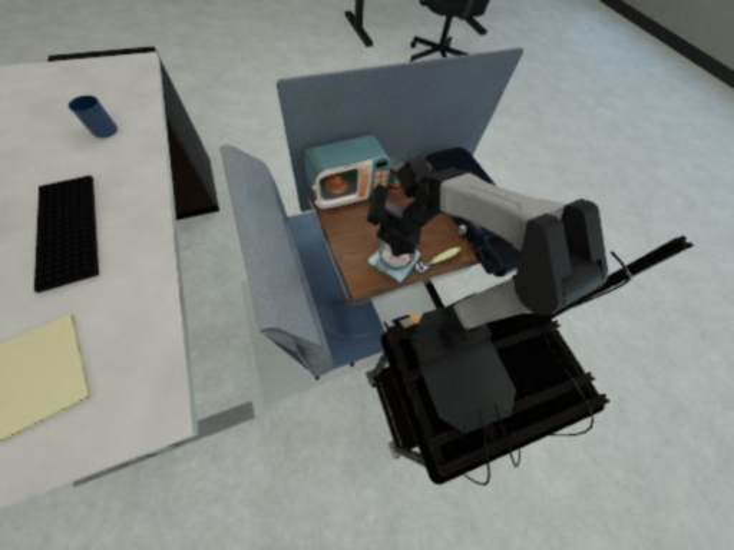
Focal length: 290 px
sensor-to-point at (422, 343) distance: 69.5 centimeters
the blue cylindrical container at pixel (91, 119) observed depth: 88.9 centimeters
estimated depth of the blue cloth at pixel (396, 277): 76.0 centimeters
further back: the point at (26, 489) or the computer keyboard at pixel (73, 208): The computer keyboard at pixel (73, 208)
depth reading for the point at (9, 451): 54.9 centimeters
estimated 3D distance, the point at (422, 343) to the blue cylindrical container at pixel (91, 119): 119.7 centimeters
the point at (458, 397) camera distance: 65.9 centimeters
